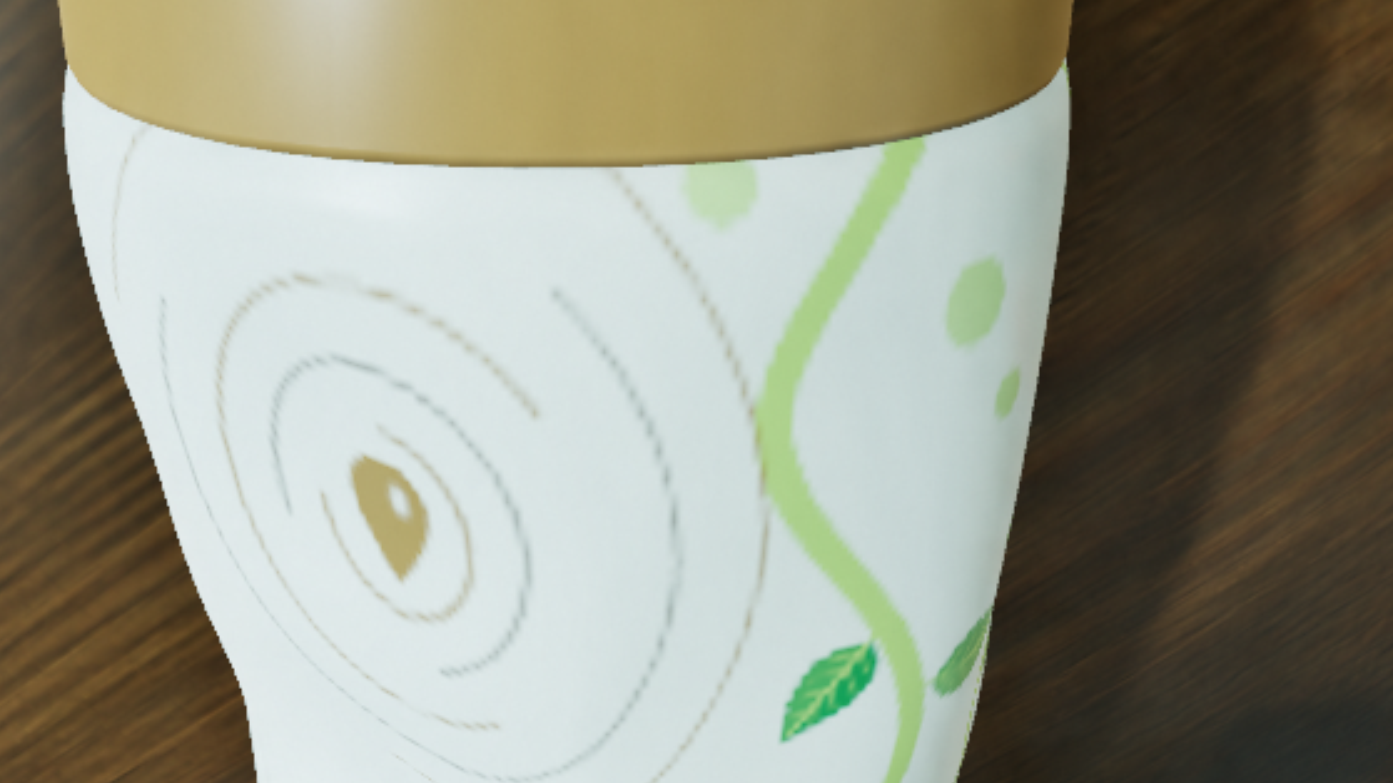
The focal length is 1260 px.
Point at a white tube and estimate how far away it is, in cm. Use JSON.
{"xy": [619, 634], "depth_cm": 4.9}
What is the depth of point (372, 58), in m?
0.037
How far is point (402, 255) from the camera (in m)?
0.040
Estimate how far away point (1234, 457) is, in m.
0.098
